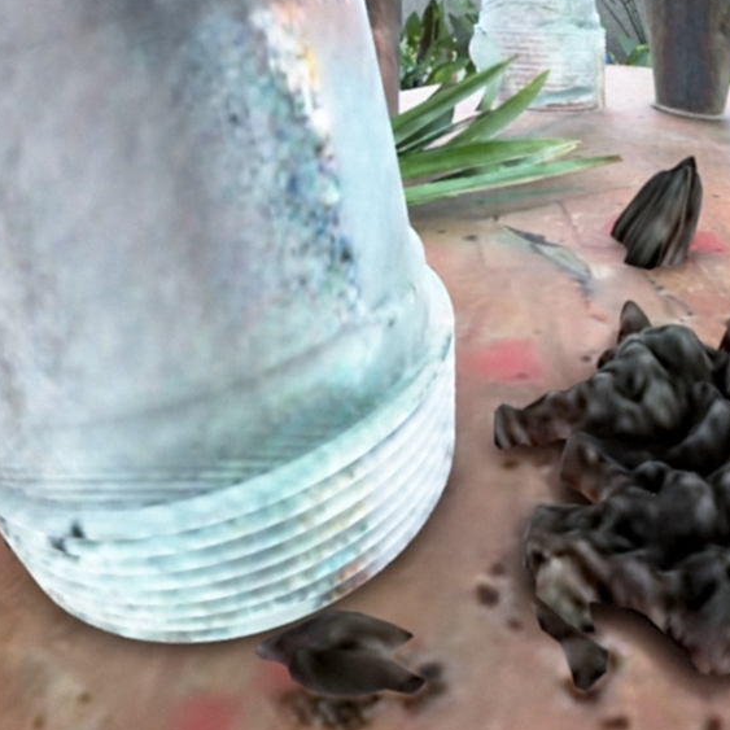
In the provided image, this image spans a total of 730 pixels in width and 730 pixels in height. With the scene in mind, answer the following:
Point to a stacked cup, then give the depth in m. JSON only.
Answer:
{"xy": [109, 241], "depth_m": 0.043}

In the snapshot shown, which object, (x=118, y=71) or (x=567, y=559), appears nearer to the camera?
(x=118, y=71)

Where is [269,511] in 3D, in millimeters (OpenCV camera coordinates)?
(-9, 14, 55)

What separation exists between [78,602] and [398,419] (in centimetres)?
4.5

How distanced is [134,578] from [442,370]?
4.3 centimetres

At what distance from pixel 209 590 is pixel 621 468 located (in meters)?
0.054

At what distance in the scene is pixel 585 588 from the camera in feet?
0.196

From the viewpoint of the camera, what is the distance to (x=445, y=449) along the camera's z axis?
77 millimetres

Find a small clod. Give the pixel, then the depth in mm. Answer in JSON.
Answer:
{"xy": [645, 224], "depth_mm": 132}

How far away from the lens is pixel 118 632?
63 mm

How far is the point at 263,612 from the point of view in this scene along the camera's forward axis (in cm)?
6.2

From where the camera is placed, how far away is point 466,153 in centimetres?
17.0

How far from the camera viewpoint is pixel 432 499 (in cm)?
7.6

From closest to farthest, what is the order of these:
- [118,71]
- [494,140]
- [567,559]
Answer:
[118,71] < [567,559] < [494,140]

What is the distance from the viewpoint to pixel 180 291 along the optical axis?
0.047m

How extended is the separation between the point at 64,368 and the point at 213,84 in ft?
0.090

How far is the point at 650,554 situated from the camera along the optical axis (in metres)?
0.060

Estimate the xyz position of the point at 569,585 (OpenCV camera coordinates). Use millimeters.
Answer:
(23, 23, 59)

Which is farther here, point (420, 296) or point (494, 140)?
point (494, 140)
